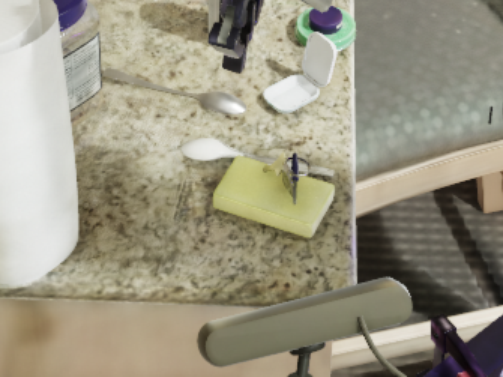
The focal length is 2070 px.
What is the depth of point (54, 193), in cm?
210.6
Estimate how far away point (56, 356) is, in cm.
226.7
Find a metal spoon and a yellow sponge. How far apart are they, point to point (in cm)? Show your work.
Metal spoon: pixel (225, 101), depth: about 233.5 cm
Yellow sponge: pixel (263, 194), depth: about 221.0 cm
Offset across the image: about 10.4 cm
Depth offset = 233.5 - 221.0 = 12.5 cm
Distance = sqrt(offset across the image^2 + depth offset^2) = sqrt(10.4^2 + 12.5^2) = 16.3 cm
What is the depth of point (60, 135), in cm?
207.7
